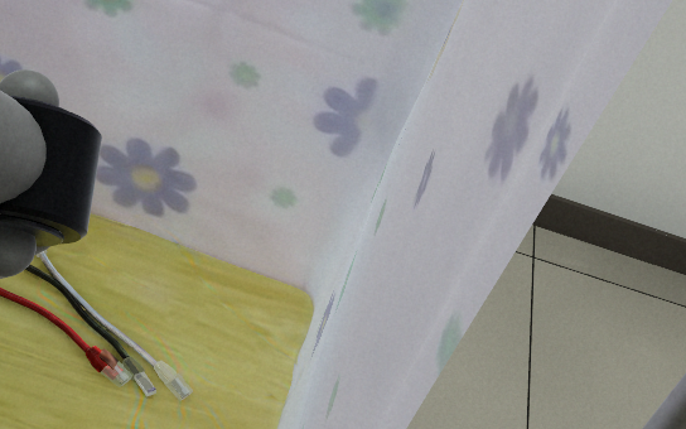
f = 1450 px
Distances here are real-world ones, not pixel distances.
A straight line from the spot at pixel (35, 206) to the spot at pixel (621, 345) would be 7 feet long.
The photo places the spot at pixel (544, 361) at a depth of 8 feet.
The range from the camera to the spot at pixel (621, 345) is 9 feet.
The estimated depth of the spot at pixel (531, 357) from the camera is 8 feet.
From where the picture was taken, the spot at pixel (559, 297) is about 9 feet away.
